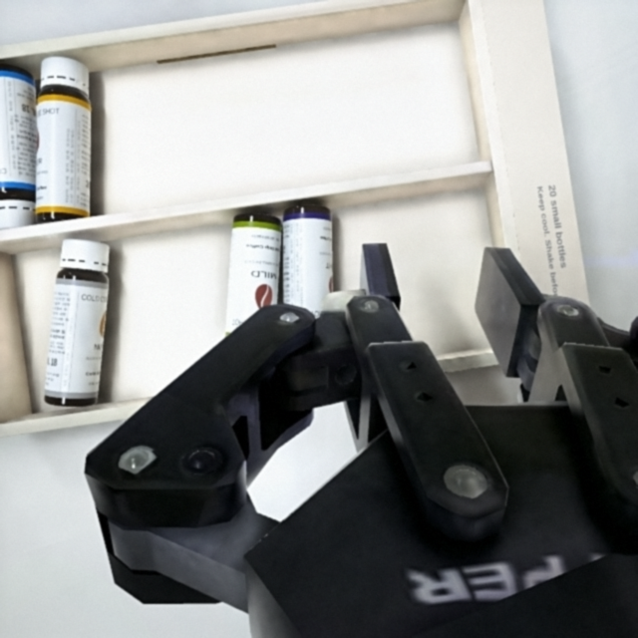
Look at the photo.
Question: Would you say the bottle @ (72, 126) is less than 40 centimeters from the gripper's fingertips?
Answer: yes

Question: Find the gripper displacement, left-right and up-down in the camera view, that aligns it with the spot at pixel (76, 378). I need it in centimeters.
Answer: left: 14.8 centimeters and down: 8.2 centimeters

Question: Still short of the spot at pixel (76, 378) after the jaws advance 9.6 centimeters straight ahead?
Answer: no

